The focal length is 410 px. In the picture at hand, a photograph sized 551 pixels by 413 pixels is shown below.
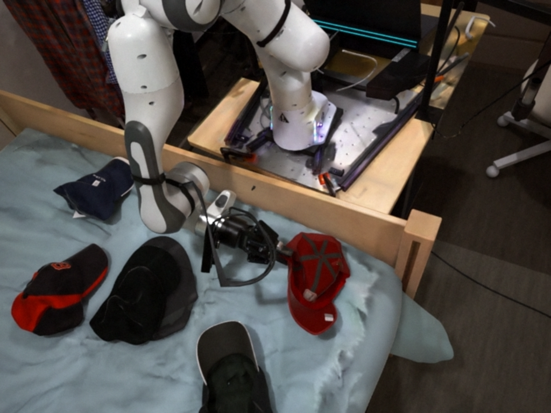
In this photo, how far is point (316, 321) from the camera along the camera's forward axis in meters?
0.90

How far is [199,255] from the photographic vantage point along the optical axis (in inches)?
44.36

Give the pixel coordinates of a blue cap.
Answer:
[117,175]

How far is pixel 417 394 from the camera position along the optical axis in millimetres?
1583

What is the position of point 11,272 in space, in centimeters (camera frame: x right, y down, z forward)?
(-76.2, 19.0, 118.1)

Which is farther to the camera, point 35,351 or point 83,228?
point 83,228

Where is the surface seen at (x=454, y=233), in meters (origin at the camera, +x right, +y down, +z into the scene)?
(0.850, 0.126, 1.942)

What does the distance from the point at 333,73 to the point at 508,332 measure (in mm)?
1248

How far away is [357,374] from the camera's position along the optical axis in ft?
2.98

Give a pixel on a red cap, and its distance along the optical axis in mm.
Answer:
(319,257), 958 mm

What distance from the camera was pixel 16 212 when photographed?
50.55 inches

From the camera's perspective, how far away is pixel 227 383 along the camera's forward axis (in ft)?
3.11

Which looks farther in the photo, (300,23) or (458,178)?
(458,178)

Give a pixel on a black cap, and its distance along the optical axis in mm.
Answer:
[141, 297], 1030 mm

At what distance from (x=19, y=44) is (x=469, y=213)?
2.25m

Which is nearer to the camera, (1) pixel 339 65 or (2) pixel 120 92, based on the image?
(1) pixel 339 65

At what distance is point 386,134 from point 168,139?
1681mm

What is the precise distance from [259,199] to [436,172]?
53.92 inches

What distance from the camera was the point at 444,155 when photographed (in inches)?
86.86

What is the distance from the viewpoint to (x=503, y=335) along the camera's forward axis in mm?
1660
